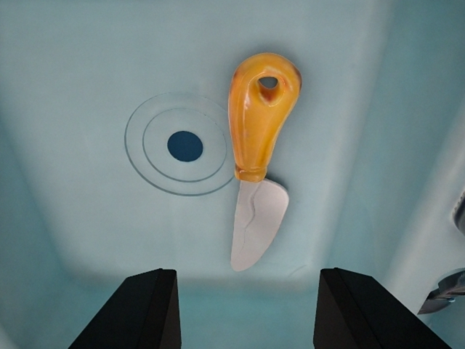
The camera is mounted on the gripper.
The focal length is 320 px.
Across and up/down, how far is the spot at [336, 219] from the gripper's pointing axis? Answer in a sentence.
The sideways and vertical offset from the gripper's axis to the spot at [336, 219] is 5.2 cm right and 1.8 cm down.
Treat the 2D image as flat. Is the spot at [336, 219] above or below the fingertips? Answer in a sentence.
The spot at [336, 219] appears above the fingertips in the 2D image.
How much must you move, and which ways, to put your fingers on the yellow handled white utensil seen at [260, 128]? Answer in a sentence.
The move is 0.8 cm right, 3.5 cm up and 7.0 cm forward.
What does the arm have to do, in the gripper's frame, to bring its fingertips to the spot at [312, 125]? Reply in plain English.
3.3 cm right, 3.4 cm up and 8.3 cm forward in the hand's frame.
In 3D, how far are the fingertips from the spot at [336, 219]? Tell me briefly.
10.5 cm away.
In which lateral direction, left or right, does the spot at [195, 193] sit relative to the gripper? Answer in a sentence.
I'd say left.
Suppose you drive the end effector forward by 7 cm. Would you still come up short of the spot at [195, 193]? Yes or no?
yes
